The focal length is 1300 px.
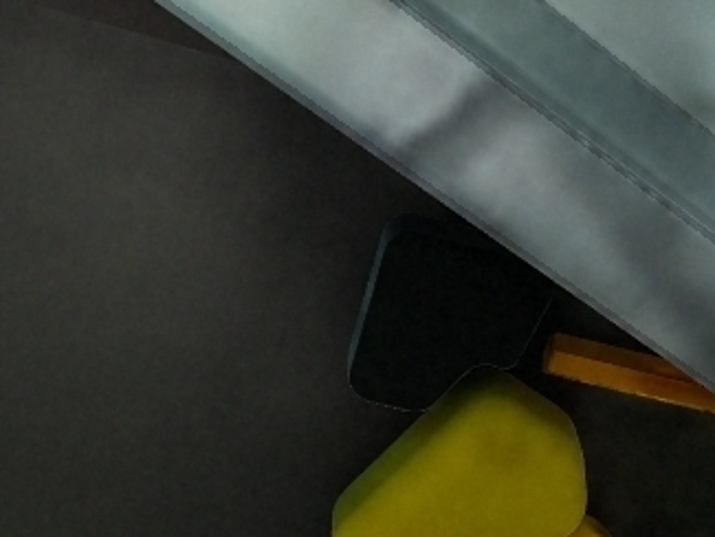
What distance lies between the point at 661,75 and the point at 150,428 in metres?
0.111

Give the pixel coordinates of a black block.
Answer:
[471, 320]

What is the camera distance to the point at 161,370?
214 mm

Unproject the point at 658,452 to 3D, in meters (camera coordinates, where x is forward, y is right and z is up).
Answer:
(0.220, 0.052, -0.031)

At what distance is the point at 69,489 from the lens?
0.222m

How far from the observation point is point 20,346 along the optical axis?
21.3cm

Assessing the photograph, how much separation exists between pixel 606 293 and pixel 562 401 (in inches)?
2.63

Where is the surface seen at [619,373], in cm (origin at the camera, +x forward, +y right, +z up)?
(20.7, 4.2, -1.7)

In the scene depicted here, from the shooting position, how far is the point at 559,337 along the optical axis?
0.679 feet

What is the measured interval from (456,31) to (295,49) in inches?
0.84

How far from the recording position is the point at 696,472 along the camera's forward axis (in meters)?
0.221

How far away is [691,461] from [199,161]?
0.318ft

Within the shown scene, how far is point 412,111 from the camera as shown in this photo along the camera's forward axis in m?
0.145

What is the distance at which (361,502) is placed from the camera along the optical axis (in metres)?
0.208

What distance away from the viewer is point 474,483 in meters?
0.203
